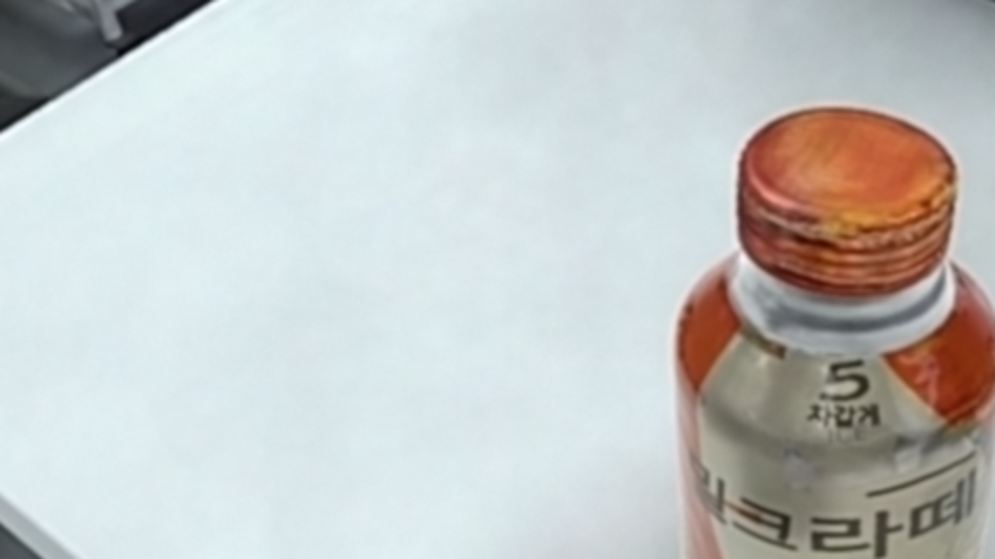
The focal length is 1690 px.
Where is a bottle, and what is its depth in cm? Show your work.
Location: (801, 396)
Edge pixels: (679, 478), (992, 488)
Span in pixels = sqrt((992 - 679)^2 + (488 - 478)^2) = 313 px
True span: about 6.0 cm
Distance = focal length * true span / span in pixels = 1690 * 6.0 / 313 = 32.4 cm
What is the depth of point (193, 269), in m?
0.52
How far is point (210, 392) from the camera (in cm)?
47.4
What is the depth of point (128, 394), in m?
0.48
